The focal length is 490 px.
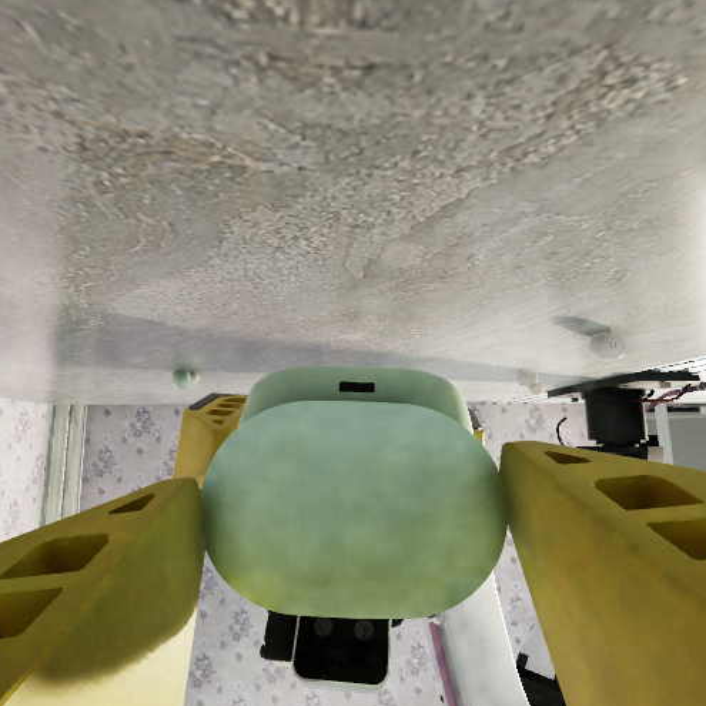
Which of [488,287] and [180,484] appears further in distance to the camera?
[488,287]

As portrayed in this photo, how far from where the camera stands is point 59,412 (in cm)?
81.2

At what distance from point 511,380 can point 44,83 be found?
50.9cm

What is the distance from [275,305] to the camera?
23.0 cm

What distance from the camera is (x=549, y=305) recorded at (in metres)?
0.237

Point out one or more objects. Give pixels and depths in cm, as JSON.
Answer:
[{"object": "light green charging case", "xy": [370, 442], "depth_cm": 9.6}, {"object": "white earbud", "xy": [614, 351], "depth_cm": 29.2}]

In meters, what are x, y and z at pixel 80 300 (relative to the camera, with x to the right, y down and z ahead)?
(-0.119, -0.023, 0.216)

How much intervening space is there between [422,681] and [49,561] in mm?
908

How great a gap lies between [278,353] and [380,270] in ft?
0.596

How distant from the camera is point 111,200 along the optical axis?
128 millimetres

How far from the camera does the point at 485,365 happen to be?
0.428 meters

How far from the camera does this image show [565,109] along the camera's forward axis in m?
0.095

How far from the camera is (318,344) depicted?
1.058 ft

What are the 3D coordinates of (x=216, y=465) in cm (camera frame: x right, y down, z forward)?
(-2.7, 2.2, 9.6)

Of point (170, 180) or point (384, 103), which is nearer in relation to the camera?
point (384, 103)

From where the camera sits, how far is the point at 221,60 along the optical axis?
81mm

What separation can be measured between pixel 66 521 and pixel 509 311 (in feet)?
0.707
